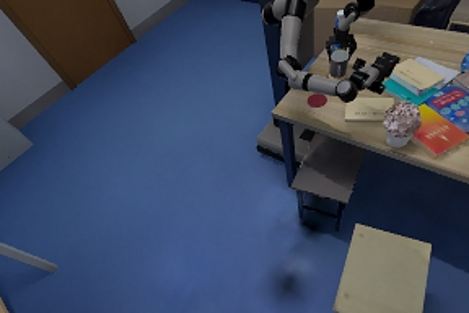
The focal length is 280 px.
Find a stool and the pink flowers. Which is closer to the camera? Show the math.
Stool: at (323, 170), depth ≈ 150.4 cm
Pink flowers: at (394, 119), depth ≈ 101.1 cm
Compare the depths: 101.1 < 150.4
Closer: pink flowers
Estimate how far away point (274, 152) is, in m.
2.030
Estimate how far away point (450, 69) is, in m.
1.250
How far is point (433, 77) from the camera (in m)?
1.212
